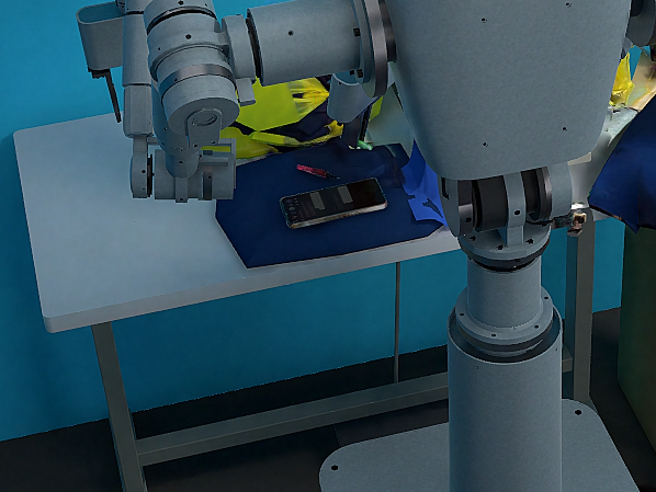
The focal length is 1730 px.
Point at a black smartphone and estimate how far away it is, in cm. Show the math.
Pixel: (316, 205)
Endpoints: (283, 214), (382, 192)
Span in pixels = sqrt((382 - 283)^2 + (214 - 192)^2) = 101 px
True span ≈ 16.4 cm
Depth = focal length * true span / span in pixels = 1730 * 16.4 / 101 = 280.9 cm
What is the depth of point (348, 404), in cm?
330.1
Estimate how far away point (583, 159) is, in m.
2.891
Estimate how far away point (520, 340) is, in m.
2.355
